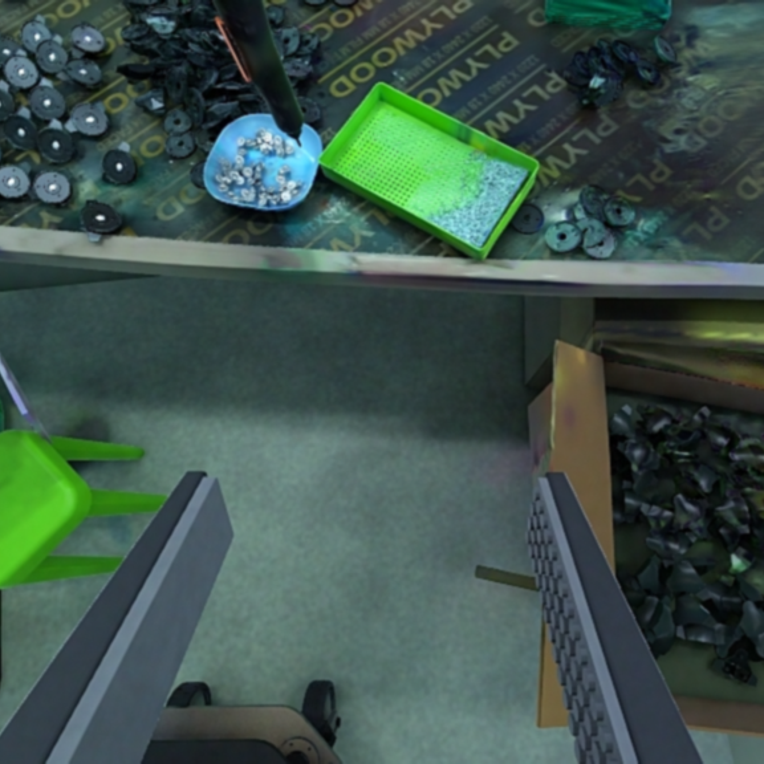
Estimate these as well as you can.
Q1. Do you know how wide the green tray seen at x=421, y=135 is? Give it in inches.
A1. 6.0 inches

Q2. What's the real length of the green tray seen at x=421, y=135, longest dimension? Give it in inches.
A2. 10.1 inches

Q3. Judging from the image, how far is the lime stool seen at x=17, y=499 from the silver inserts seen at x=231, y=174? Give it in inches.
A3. 27.4 inches

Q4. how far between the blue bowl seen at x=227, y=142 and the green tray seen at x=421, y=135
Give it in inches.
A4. 10.2 inches

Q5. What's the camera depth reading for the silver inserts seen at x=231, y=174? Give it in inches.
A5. 25.6 inches

